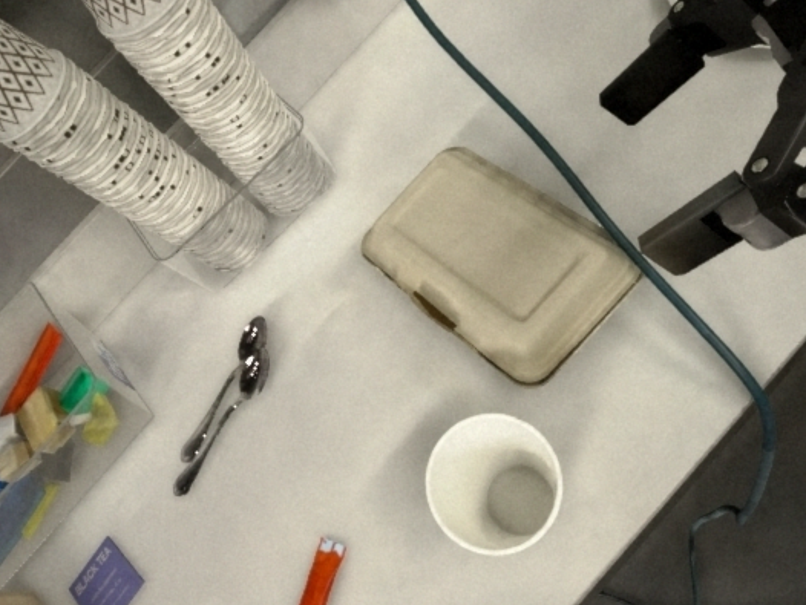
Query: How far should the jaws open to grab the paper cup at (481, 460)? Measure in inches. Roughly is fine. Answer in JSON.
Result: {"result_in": 3}
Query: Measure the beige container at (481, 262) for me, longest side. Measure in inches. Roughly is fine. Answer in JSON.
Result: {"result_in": 8}
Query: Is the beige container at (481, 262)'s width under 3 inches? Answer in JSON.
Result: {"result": false}
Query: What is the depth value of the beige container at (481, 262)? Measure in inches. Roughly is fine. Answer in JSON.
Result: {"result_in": 20}
